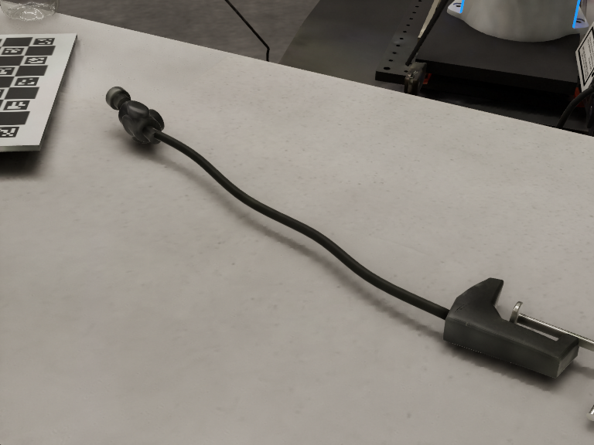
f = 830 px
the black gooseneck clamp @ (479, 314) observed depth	58 centimeters
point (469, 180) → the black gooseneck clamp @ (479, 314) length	21 centimeters
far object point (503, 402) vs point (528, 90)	point (528, 90)
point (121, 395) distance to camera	54 centimeters
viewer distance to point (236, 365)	57 centimeters
